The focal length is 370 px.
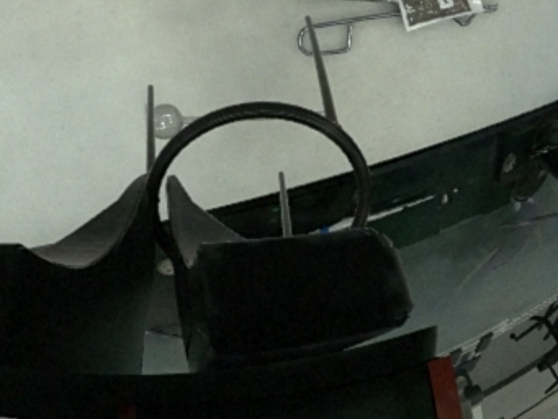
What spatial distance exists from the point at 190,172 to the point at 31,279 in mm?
329

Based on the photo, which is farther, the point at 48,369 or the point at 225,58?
the point at 225,58

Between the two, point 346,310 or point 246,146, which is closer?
point 346,310

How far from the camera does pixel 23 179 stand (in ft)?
1.03

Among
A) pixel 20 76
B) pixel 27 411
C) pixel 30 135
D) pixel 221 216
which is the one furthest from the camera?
pixel 221 216

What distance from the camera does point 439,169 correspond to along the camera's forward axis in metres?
0.42

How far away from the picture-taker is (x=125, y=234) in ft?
0.27

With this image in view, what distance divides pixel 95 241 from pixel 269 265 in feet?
0.19

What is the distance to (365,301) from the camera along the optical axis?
33 millimetres

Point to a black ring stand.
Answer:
(157,162)

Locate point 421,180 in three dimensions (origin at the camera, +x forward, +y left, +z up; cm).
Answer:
(42.0, -16.8, 2.7)

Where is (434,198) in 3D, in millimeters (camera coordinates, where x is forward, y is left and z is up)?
(443, -194, 6)

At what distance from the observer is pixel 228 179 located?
36.5 centimetres

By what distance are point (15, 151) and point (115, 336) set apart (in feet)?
1.05

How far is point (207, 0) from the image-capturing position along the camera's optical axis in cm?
26.1

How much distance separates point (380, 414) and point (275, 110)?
3.68 inches

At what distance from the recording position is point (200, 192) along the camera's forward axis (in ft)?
1.21

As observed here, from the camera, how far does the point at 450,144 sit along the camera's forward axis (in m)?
0.41
